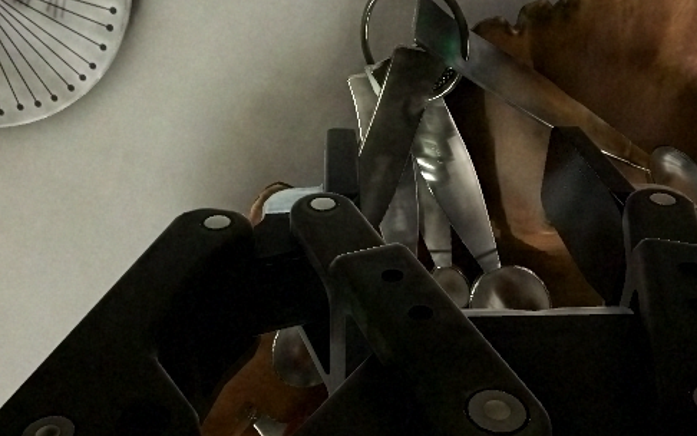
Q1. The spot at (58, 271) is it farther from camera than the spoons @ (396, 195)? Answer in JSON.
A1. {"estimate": true}

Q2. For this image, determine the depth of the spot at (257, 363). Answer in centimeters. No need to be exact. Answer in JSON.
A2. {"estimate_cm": 26}

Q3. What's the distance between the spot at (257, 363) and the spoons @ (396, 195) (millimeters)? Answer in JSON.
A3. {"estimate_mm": 92}

